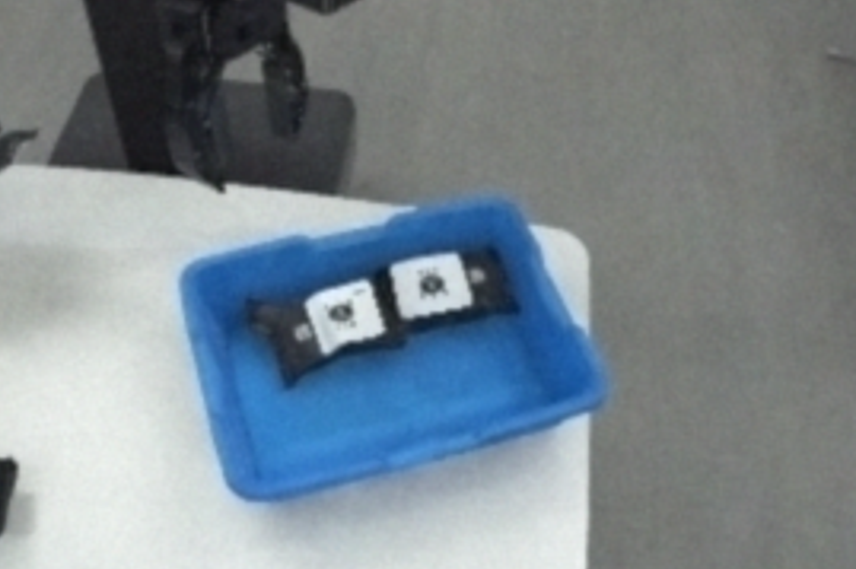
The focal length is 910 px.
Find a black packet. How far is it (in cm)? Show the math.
Position in the image: (440, 303)
Edge pixels: (391, 301), (508, 276)
Span in the image = sqrt((508 - 391)^2 + (301 - 276)^2) = 120 px
Real span ≈ 11.3 cm
Depth = focal length * real span / span in the image = 910 * 11.3 / 120 = 85.7 cm
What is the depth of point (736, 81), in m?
2.267
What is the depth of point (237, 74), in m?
2.187
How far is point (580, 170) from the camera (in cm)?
203.8
